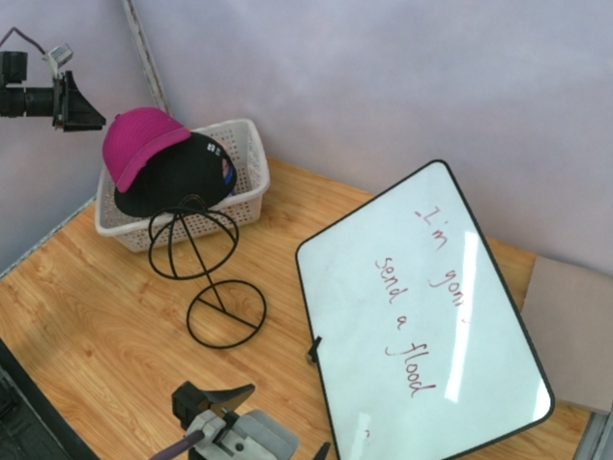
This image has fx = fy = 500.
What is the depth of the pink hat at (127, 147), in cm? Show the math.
Physical span: about 15.6 cm
Edge pixels: (106, 166), (167, 113)
Span in pixels = sqrt((167 - 106)^2 + (166 - 113)^2) = 81 px
Depth = focal length * physical span / span in pixels = 500 * 15.6 / 81 = 96.3 cm
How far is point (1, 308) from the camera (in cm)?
92.1
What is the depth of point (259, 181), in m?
0.993
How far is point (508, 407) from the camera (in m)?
0.508
